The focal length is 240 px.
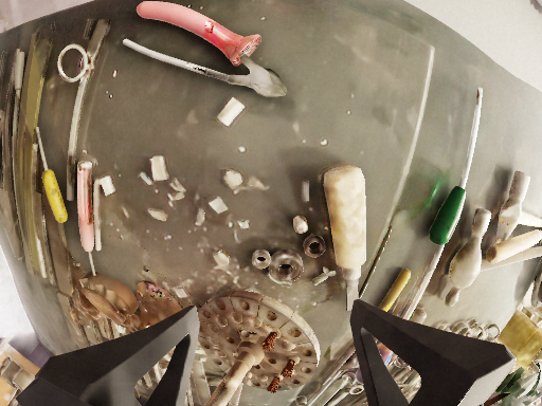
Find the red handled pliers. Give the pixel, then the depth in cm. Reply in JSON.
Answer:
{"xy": [256, 78], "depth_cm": 15.6}

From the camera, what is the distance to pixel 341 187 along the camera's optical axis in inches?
6.55

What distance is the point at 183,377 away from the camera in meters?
0.080

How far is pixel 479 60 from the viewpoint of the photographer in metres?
0.155

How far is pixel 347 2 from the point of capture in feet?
0.489

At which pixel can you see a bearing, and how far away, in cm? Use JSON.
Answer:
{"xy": [277, 259], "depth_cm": 20.7}

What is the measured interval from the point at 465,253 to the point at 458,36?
22.4cm

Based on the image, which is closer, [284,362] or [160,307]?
[284,362]

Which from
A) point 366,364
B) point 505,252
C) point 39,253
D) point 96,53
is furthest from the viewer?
point 39,253

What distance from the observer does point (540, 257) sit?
229 millimetres

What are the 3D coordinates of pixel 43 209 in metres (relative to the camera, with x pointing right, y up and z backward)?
(-0.276, -0.008, -0.206)

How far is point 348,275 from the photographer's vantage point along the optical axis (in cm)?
19.8

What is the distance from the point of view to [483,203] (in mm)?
201

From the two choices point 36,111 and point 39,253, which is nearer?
point 36,111

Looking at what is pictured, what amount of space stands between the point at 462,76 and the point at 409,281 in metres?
0.222

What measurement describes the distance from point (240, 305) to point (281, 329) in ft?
0.138

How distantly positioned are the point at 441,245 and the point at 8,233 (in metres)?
0.560

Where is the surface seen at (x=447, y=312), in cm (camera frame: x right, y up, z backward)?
(24.2, -15.0, -25.1)

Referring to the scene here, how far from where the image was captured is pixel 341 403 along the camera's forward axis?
12.62 inches

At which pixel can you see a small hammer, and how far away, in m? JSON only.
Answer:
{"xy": [526, 242], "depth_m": 0.182}
